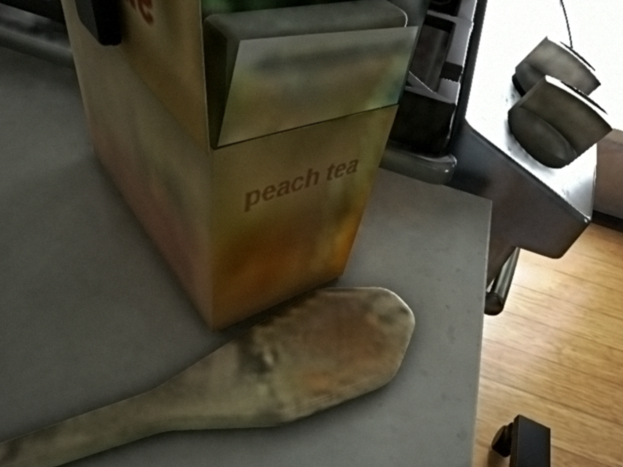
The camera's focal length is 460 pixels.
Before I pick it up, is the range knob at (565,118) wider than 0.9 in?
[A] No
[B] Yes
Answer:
B
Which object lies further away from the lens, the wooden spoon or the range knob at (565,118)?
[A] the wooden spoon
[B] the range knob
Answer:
B
